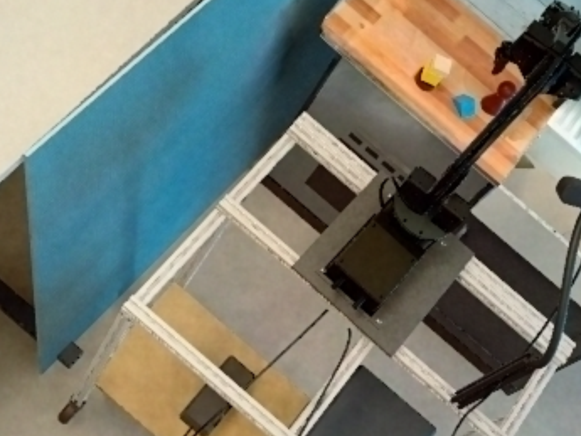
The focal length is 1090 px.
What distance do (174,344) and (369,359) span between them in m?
0.823

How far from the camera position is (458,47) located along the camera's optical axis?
187.8 cm

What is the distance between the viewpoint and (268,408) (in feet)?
6.251

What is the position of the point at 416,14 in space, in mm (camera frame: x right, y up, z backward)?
(216, 349, -1878)

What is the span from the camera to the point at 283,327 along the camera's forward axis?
216.4cm

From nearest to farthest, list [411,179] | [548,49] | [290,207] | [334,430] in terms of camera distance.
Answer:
1. [548,49]
2. [411,179]
3. [334,430]
4. [290,207]

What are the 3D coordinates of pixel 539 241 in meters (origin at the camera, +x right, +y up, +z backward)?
(0.416, -0.039, -1.825)

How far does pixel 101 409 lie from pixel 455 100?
0.843m

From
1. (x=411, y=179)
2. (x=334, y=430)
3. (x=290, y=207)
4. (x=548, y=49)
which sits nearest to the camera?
(x=548, y=49)

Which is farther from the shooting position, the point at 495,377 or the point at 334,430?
the point at 334,430

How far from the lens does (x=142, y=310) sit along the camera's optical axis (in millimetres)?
1455

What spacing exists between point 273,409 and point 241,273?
1.187 ft

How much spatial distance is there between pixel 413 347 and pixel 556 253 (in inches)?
19.85

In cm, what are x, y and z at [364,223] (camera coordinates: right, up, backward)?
(10.8, -0.7, -159.9)

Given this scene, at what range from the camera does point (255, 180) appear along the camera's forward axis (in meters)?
1.604

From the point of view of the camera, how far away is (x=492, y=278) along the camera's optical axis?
1649 millimetres

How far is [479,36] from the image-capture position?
190.3cm

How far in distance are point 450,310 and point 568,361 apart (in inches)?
9.90

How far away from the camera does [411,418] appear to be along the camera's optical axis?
1.696 m

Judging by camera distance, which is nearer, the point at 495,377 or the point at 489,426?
the point at 495,377

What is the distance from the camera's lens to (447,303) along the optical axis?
85.08 inches

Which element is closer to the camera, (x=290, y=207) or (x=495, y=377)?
(x=495, y=377)

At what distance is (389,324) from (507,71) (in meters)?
0.580
